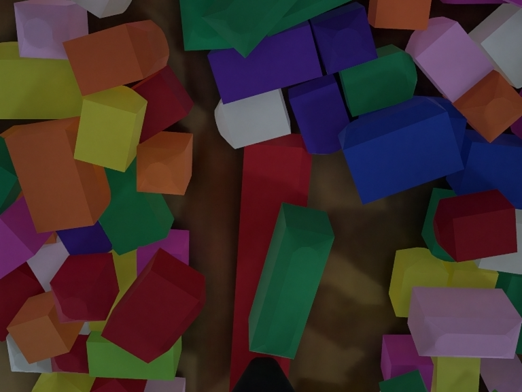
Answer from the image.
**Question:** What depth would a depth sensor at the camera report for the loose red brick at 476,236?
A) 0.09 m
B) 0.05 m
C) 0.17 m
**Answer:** A)

